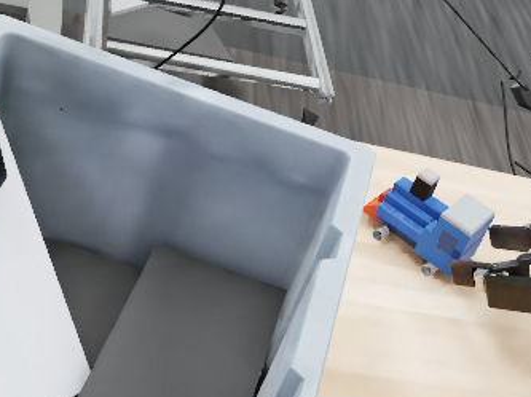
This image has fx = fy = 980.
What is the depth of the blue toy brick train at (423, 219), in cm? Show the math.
Physical span ~ 10.0 cm
Endpoints: (382, 191), (474, 253)
Span in the image = sqrt((474 - 382)**2 + (253 - 191)**2) = 111 px
Distance = focal length * physical span / span in the image = 980 * 10.0 / 111 = 88.3 cm
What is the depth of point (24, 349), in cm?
57.9
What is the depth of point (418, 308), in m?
0.840
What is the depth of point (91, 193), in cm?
71.7
